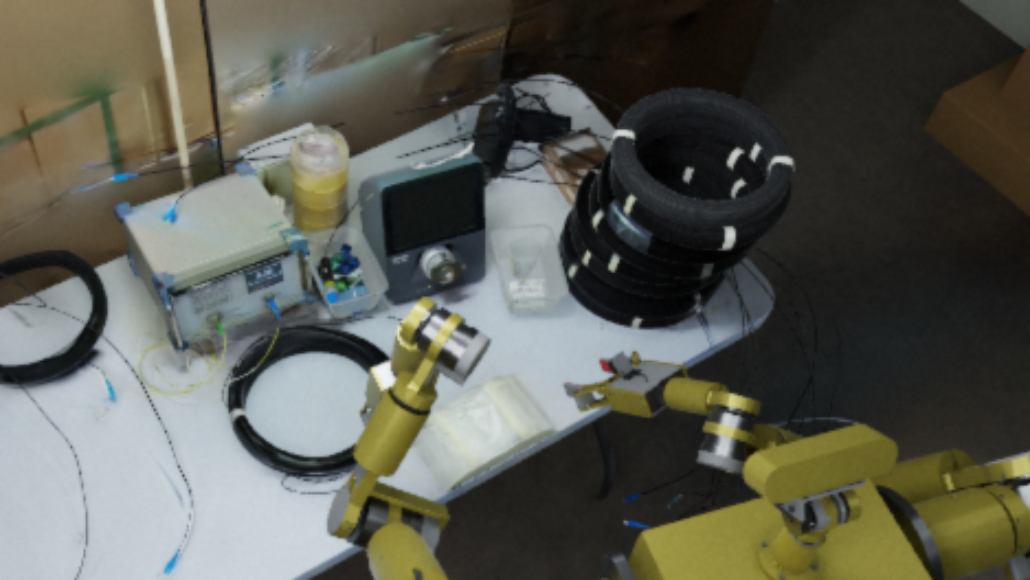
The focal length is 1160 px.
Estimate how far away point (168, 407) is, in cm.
206.7
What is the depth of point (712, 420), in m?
1.605
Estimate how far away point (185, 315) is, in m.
2.035
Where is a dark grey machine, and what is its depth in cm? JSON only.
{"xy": [431, 209], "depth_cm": 209.4}
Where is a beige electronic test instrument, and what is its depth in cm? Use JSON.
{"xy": [233, 253], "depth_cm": 202.3}
